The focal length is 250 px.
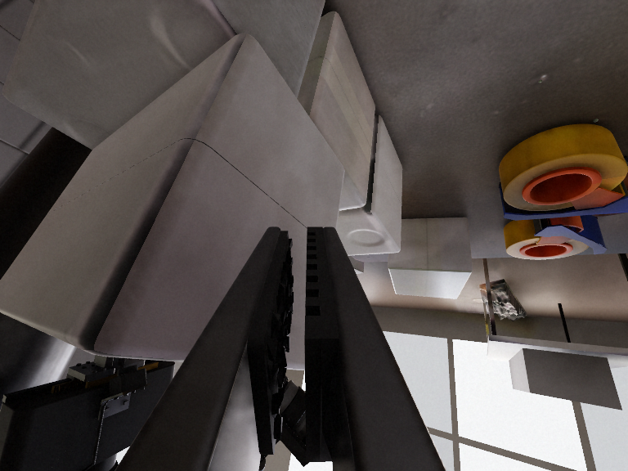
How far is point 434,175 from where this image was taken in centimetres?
41.7

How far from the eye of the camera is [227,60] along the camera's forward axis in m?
0.117

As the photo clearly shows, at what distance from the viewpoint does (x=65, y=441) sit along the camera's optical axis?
0.745 feet

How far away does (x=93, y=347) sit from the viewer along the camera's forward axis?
0.217 feet

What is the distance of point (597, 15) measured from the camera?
8.37 inches

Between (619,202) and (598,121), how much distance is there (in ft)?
0.362

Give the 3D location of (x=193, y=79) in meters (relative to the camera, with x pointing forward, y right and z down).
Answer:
(0.135, -0.065, -0.084)

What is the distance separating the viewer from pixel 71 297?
0.276 feet

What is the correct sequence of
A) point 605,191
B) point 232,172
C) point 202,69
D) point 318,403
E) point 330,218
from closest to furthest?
point 318,403 < point 232,172 < point 202,69 < point 330,218 < point 605,191

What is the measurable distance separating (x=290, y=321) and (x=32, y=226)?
0.408m

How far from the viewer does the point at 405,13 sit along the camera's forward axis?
23.3cm

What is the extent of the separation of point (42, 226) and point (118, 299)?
0.197 meters

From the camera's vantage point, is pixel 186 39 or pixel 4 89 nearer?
pixel 186 39

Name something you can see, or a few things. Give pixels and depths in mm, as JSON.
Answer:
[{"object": "tape dispenser", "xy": [588, 155], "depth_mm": 277}, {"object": "white box", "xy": [251, 138], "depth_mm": 118}]

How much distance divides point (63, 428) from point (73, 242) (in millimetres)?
235

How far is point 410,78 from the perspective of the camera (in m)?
0.284

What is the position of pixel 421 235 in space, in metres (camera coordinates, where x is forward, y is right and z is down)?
(0.520, 0.225, -0.001)

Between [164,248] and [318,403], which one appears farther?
[164,248]
